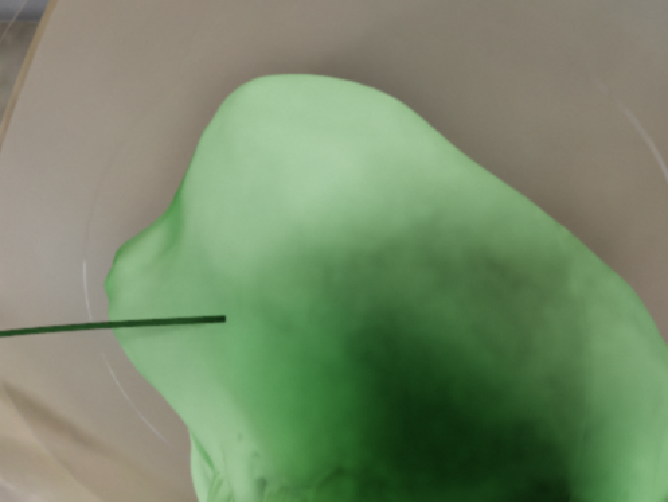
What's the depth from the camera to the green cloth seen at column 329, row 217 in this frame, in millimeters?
It's about 61 millimeters away.
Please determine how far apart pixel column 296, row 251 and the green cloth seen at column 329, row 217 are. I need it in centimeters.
Approximately 0.5 centimeters.
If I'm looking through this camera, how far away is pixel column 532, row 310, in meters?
Roughly 0.059 meters.
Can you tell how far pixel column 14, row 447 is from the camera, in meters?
Depth: 0.188 meters.
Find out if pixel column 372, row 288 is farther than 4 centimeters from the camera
yes
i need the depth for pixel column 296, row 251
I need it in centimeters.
The depth is 6.1 centimeters.
